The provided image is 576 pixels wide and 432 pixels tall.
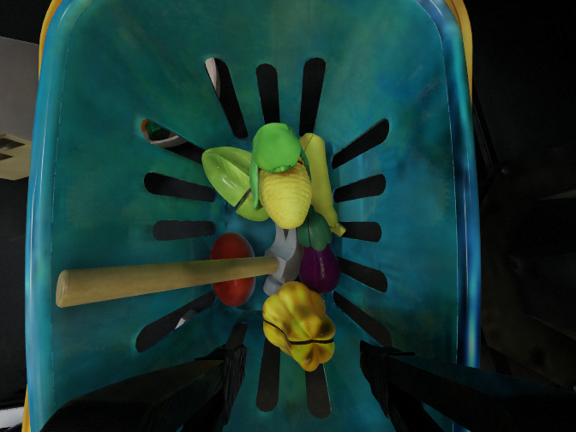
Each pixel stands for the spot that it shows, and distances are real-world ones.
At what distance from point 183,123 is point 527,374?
350 millimetres

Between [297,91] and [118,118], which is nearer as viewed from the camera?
[118,118]

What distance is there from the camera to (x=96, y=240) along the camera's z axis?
10.6 cm

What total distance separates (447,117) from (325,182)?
0.100 meters

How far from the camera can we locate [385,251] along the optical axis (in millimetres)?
135

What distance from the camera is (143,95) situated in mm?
129

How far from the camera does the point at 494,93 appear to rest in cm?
22.3

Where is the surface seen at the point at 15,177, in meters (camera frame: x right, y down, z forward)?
(-0.261, -0.038, 0.208)

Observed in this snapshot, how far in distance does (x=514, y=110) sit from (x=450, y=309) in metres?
0.260

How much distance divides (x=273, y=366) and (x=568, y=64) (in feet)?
1.438

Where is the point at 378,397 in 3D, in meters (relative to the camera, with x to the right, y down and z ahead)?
(0.040, 0.079, 0.094)

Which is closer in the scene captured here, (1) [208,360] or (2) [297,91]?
(1) [208,360]

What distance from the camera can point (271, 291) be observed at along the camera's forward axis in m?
0.187

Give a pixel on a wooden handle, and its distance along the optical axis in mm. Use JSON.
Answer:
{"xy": [278, 270], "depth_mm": 180}

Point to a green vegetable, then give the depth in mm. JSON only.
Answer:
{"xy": [231, 183], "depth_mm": 179}

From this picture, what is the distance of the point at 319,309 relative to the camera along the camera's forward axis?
154mm

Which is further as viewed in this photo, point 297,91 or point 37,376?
point 297,91

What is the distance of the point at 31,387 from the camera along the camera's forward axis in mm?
84

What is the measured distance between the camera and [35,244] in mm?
86

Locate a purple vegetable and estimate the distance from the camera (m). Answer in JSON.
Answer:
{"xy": [327, 267], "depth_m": 0.170}
